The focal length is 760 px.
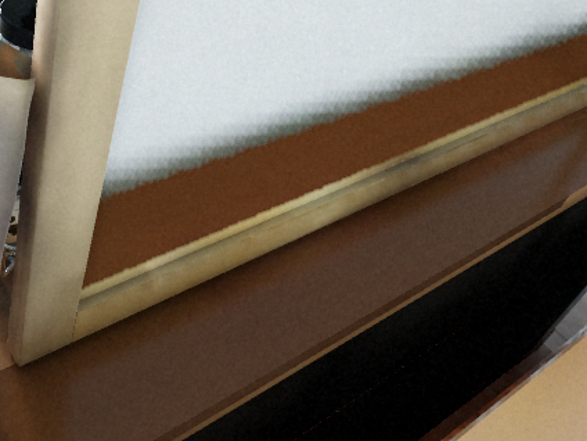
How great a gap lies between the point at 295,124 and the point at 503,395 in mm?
1322

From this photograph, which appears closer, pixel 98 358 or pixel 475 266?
pixel 98 358

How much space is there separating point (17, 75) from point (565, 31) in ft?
1.918

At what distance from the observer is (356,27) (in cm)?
51.1

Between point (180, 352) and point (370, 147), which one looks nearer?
point (180, 352)

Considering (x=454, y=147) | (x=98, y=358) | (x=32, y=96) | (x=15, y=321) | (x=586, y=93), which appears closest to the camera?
(x=32, y=96)

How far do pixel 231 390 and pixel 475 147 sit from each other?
42.2 cm

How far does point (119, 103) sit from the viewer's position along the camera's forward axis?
40.8 cm

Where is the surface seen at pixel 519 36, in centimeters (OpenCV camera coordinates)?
(20.8, -16.9, 71.5)

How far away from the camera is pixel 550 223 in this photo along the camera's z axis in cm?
97.9

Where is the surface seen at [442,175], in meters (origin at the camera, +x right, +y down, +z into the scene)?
(0.162, -0.049, 0.843)

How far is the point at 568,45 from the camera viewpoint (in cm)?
82.2

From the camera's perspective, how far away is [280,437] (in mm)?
826

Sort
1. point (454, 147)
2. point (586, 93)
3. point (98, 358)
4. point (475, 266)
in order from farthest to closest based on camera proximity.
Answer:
point (586, 93), point (475, 266), point (454, 147), point (98, 358)

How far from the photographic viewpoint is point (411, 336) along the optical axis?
0.906m

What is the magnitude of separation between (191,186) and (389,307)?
259 mm

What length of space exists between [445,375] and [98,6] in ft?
3.455

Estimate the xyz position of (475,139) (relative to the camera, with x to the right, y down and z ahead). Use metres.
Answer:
(0.194, -0.087, 0.830)

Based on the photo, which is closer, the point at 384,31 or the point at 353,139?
the point at 384,31

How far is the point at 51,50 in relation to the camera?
339mm

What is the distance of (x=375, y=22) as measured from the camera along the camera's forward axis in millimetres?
524

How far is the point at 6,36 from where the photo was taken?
1.436 ft

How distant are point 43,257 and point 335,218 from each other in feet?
1.115
